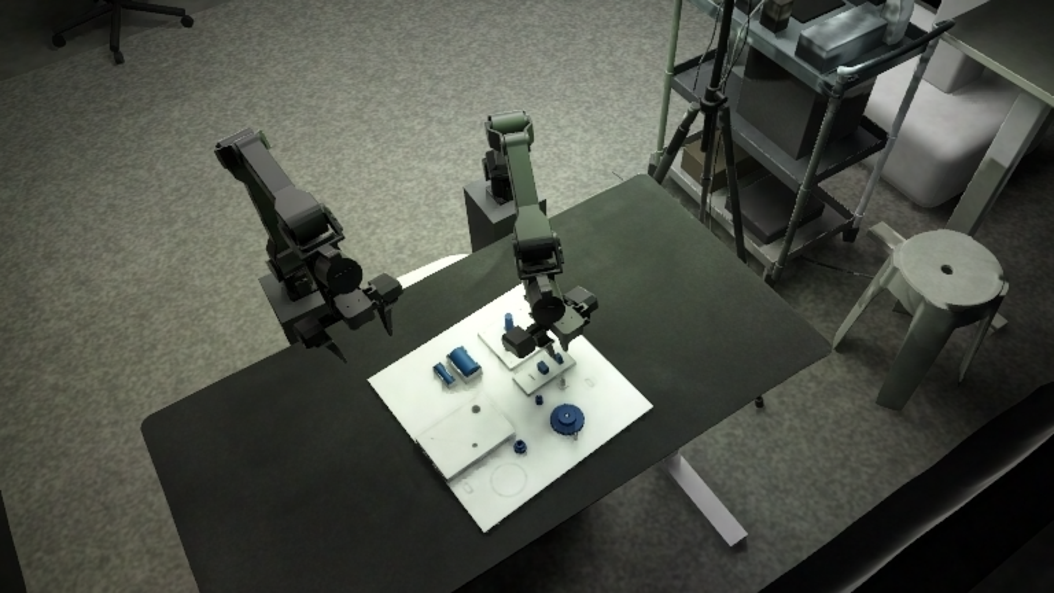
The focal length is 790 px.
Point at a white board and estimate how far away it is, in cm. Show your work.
Pixel: (508, 385)
Opposite edges: (425, 457), (584, 338)
Apparent size = sqrt((584 - 425)**2 + (457 - 338)**2) = 199 px
Real size ~ 38.4 cm
Distance = focal length * real size / apparent size = 790 * 38.4 / 199 = 152.4 cm
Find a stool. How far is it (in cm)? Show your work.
Pixel: (921, 258)
Opposite edges: (886, 375), (978, 242)
Apparent size = sqrt((978 - 886)**2 + (375 - 242)**2) = 162 px
Real size ~ 44.0 cm
Distance = focal length * real size / apparent size = 790 * 44.0 / 162 = 214.6 cm
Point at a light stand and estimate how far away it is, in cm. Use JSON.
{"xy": [717, 98], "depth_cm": 181.4}
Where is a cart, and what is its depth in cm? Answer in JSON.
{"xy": [793, 175], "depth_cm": 237.0}
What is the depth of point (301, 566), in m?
1.30
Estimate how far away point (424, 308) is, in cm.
161.8
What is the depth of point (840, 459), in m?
2.30
